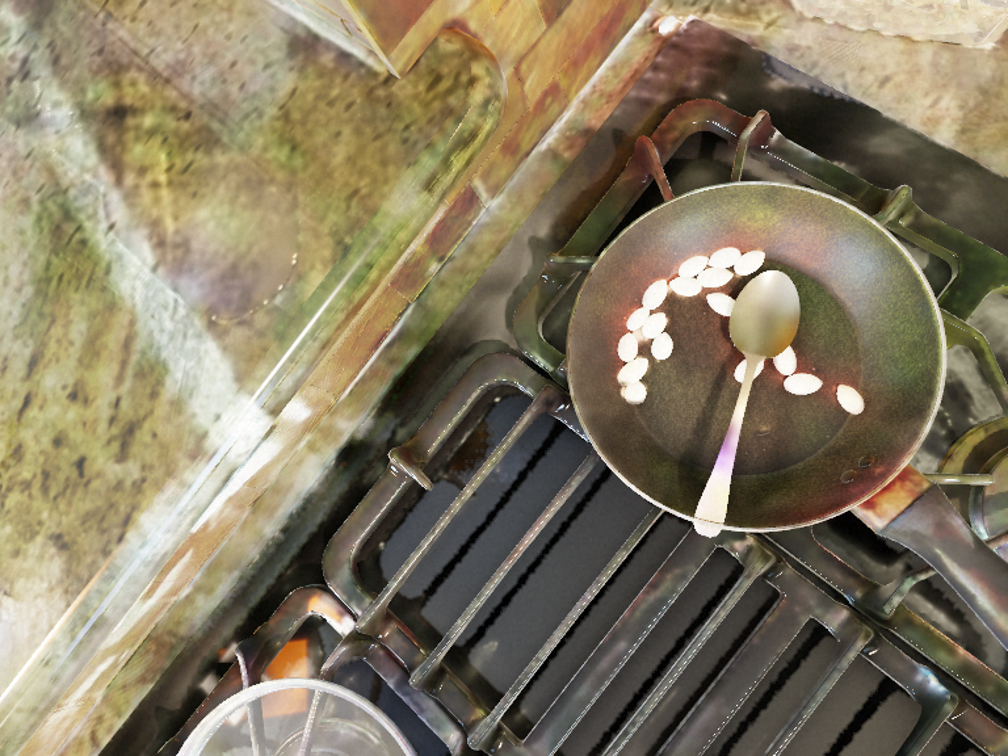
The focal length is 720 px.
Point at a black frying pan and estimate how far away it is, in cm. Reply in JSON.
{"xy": [830, 456], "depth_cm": 41.2}
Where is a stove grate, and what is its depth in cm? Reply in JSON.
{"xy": [752, 655], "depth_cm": 43.1}
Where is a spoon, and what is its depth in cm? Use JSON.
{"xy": [759, 319], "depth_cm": 43.7}
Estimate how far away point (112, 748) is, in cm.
54.8
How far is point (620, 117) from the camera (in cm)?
55.6
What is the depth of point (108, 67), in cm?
47.4
